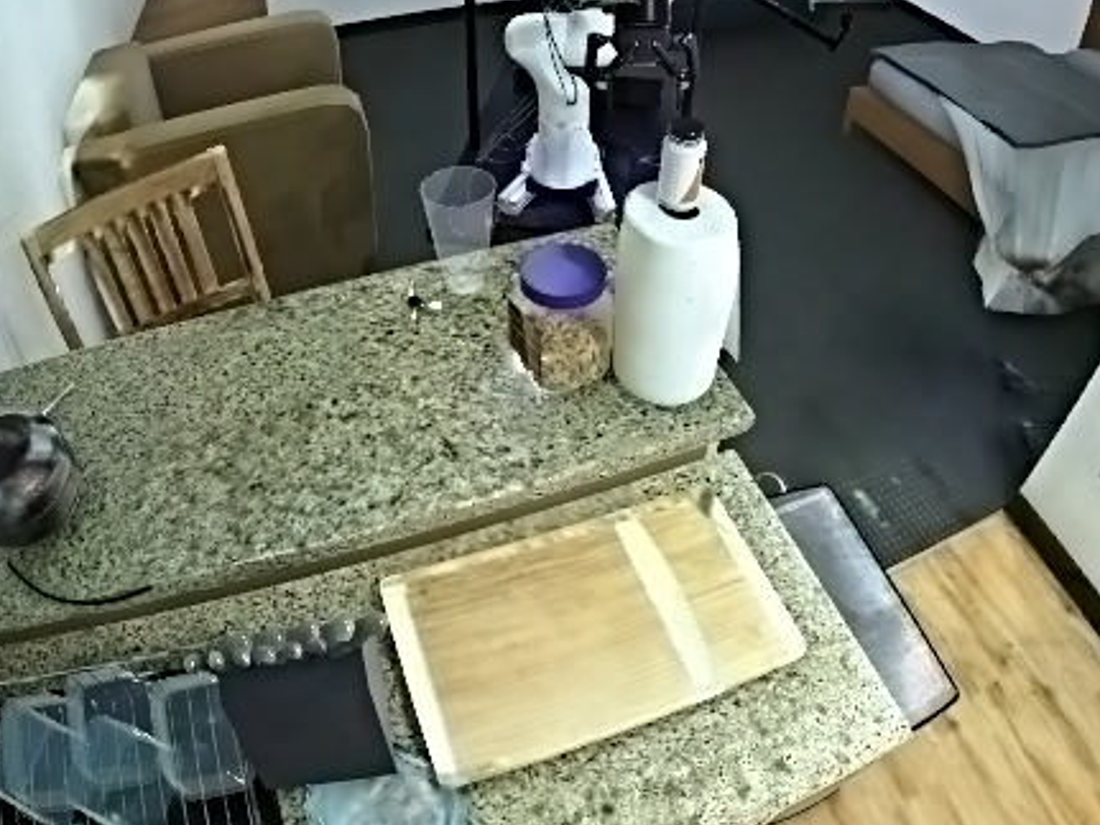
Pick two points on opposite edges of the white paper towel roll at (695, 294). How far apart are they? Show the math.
Actual span ≈ 15.9 cm
Edge pixels: (615, 292), (739, 296)
Apparent span = √((739 − 615)² + (296 − 292)²) = 124 px
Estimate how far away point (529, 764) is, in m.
0.802
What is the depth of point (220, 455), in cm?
97.3
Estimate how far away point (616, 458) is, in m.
0.998
